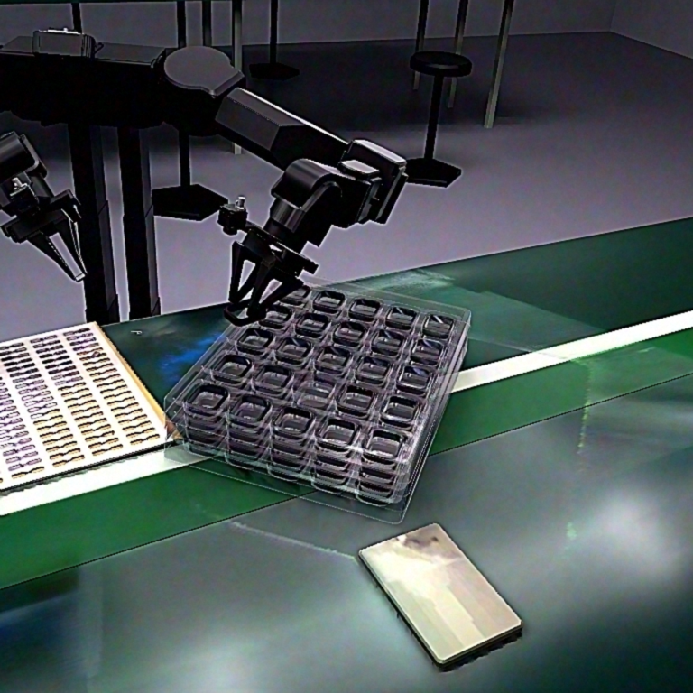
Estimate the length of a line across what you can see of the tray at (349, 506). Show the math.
Real size ≈ 30.2 cm
Edge pixels: (162, 453), (403, 517)
Size in the image = √((403 - 162)² + (517 - 453)²) = 249 px
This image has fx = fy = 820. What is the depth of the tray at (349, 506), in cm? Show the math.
Distance = focal length × real size / size in the image = 820 × 30.2 / 249 = 99.5 cm
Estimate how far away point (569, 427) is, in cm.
111.6
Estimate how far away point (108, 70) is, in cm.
137.7
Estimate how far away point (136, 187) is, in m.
1.624
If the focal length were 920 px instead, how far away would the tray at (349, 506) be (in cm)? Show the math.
Distance = focal length × real size / size in the image = 920 × 30.2 / 249 = 111.6 cm
